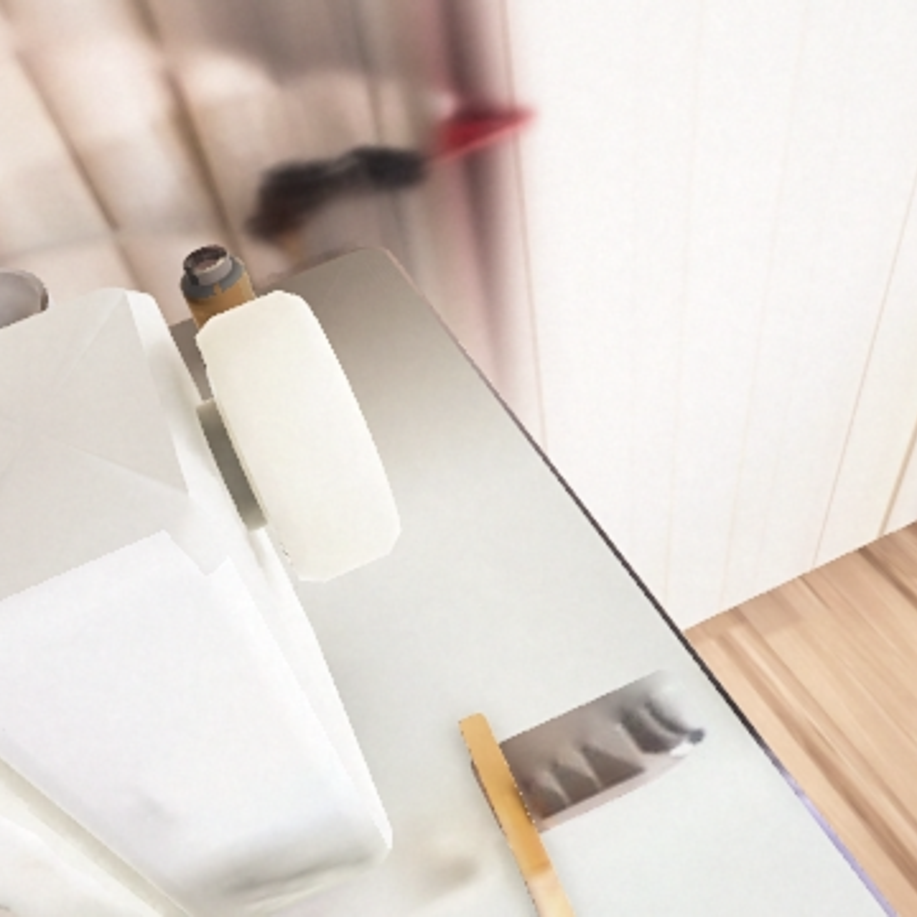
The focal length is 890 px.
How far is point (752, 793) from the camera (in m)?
0.324
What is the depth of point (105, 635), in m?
0.201
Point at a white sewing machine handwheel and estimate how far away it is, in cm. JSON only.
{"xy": [301, 441], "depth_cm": 21.7}
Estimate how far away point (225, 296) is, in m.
0.516
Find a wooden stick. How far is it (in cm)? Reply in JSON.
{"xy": [492, 773], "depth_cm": 34.9}
